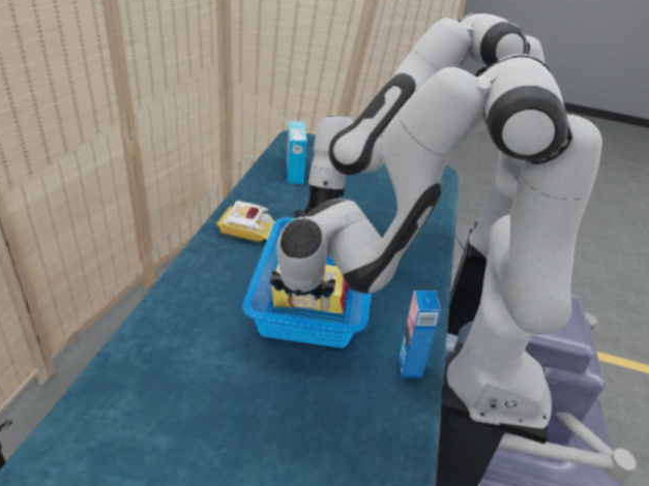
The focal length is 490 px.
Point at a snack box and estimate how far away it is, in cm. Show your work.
Position in the image: (293, 162)
Endpoints: (294, 183), (298, 121)
Span in the image = sqrt((298 - 294)^2 + (183 - 121)^2) = 62 px
Actual span ≈ 21.1 cm
Depth = focal length * actual span / span in the image = 490 * 21.1 / 62 = 166.8 cm
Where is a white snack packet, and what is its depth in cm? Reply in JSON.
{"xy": [239, 213], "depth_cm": 134.7}
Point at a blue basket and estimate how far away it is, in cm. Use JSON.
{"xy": [356, 322], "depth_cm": 108.6}
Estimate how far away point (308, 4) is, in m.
2.037
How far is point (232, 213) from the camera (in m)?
1.348
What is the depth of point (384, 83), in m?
2.232
